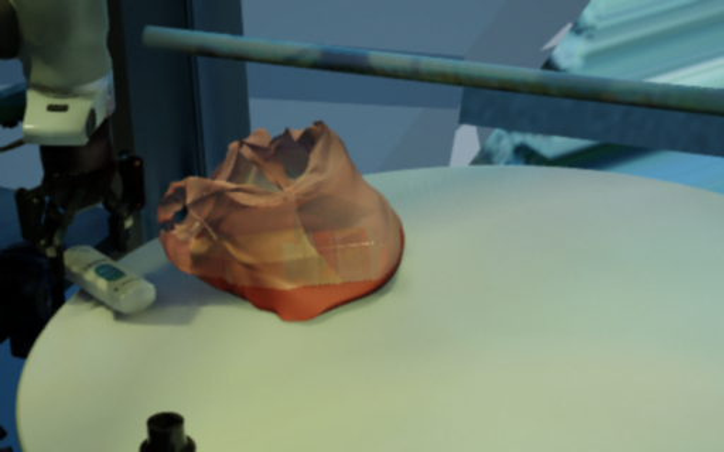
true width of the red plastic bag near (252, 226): 0.19 metres
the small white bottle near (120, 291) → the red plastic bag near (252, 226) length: 0.15 metres
